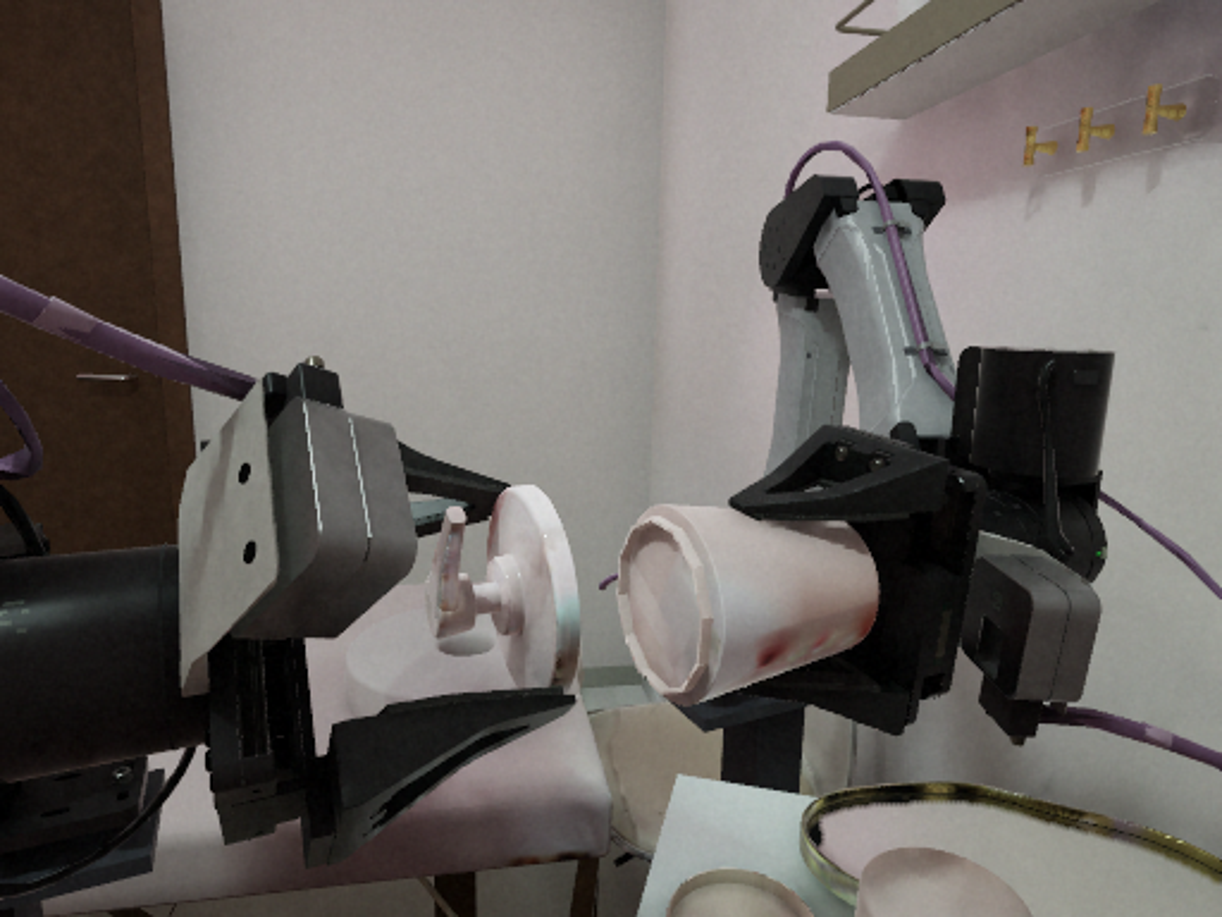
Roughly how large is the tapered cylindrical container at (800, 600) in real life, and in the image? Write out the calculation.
Physical size ≈ 10.5 cm
Edge pixels: (620, 624), (861, 538)
Size in pixels = sqrt((861 - 620)^2 + (624 - 538)^2) = 256 px
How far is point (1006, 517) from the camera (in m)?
0.347
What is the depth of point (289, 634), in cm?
16.6
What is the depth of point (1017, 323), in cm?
76.8
